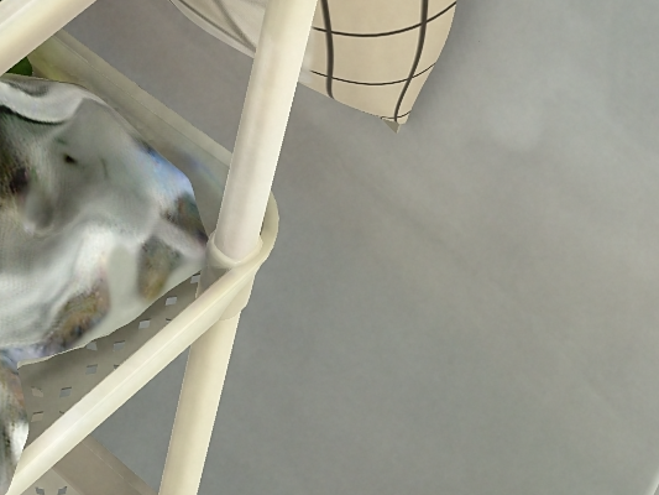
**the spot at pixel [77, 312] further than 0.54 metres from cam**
yep

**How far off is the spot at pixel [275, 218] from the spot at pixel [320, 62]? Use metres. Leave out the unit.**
0.059

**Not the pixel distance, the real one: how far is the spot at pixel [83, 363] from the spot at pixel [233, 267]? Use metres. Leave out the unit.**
0.067

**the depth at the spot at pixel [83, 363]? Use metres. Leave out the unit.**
1.136

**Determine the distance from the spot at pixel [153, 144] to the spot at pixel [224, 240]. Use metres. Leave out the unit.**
0.068

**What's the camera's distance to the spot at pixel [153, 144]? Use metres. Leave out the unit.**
1.161

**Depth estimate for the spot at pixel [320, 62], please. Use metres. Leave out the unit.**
1.115

